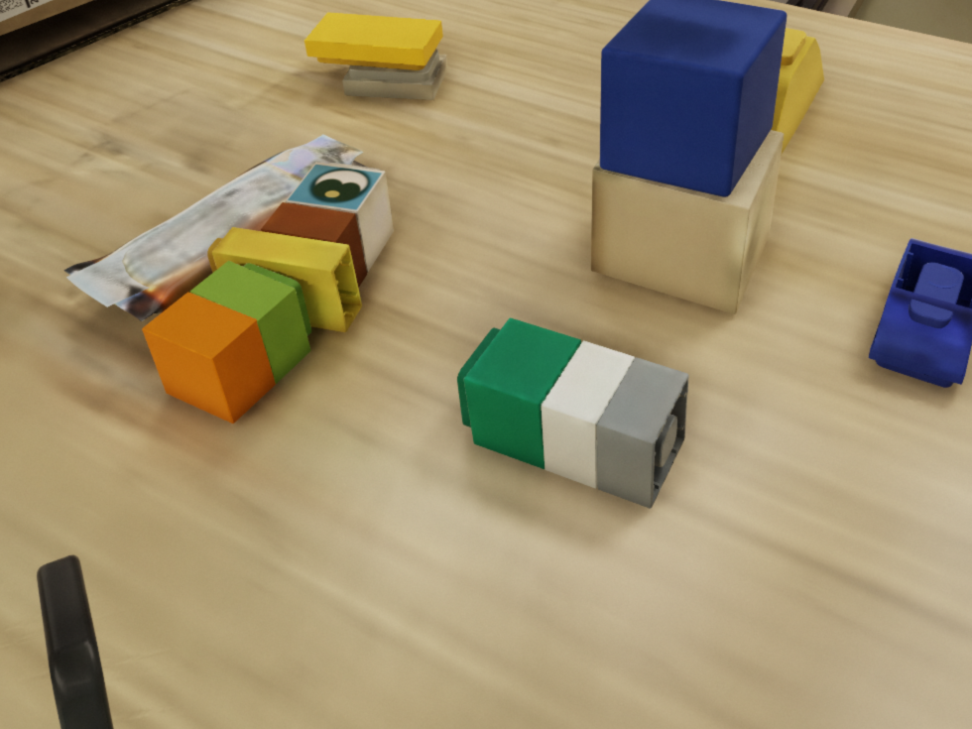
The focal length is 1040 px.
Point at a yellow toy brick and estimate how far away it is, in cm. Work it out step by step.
Position in the image: (377, 37)
Edge pixels: (307, 36), (437, 46)
Span in the image = sqrt((437 - 307)^2 + (46 - 36)^2) = 130 px
Physical span: about 6.6 cm
Distance = focal length * physical span / span in the image = 1040 * 6.6 / 130 = 52.8 cm
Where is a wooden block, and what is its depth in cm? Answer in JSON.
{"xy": [712, 255], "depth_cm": 39.1}
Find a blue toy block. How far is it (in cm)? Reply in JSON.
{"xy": [656, 90], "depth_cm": 36.2}
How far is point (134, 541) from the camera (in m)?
0.33
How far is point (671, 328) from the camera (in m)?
0.40
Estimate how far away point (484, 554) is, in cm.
32.2
